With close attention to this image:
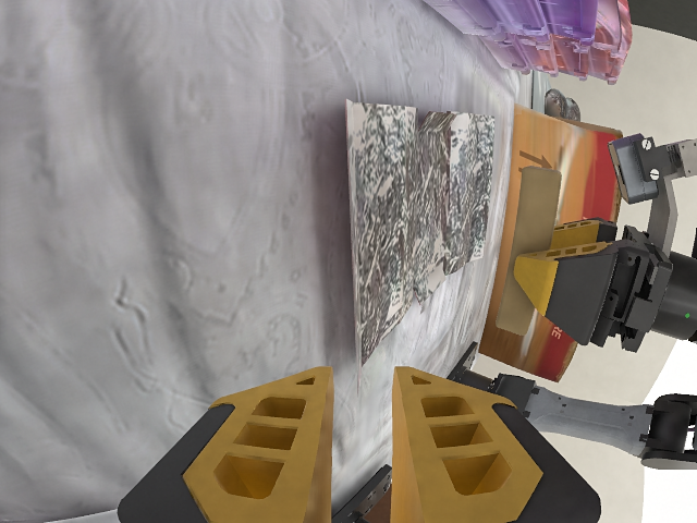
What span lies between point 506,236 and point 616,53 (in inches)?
14.94

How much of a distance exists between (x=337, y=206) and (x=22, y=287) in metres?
0.14

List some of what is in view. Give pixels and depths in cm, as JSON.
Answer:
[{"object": "brown wooden block", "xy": [541, 210], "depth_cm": 16.7}]

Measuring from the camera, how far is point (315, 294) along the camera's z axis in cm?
16.1

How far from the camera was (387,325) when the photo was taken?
21.8cm

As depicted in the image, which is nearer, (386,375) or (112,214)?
(112,214)

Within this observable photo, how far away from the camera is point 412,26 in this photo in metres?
0.17

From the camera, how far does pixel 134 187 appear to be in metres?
0.08

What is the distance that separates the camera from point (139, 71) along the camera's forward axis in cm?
6.8

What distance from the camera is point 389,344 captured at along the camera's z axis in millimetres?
249

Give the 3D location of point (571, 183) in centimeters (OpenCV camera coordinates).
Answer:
(35.1, -12.3, 39.5)

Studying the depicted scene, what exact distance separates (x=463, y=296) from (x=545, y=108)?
83.8 cm

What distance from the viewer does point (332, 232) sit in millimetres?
160

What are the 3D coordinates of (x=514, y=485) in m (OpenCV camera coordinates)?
(0.025, 0.033, 0.033)

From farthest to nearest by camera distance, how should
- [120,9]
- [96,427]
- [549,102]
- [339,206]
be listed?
[549,102], [339,206], [96,427], [120,9]

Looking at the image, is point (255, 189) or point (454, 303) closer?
point (255, 189)

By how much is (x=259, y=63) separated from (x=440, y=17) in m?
0.19

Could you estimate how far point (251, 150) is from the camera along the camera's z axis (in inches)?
4.33
